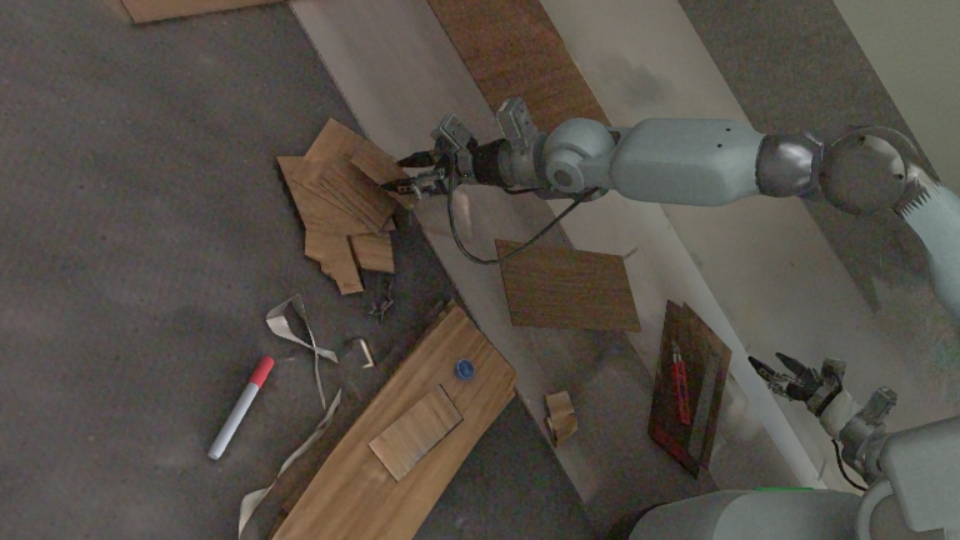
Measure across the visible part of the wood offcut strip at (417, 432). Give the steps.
Actual size ≈ 6.4 cm
Opposite edges: (402, 414), (432, 449)
Size in the image = √((432 - 402)² + (449 - 414)²) = 46 px
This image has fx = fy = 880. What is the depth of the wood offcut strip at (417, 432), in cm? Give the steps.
Depth = focal length · actual size / size in the image = 880 · 6.4 / 46 = 122.4 cm
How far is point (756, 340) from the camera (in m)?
1.823
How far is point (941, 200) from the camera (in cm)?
90.5
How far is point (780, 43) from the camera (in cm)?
159.0
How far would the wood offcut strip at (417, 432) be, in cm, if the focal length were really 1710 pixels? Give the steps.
Depth = focal length · actual size / size in the image = 1710 · 6.4 / 46 = 237.9 cm
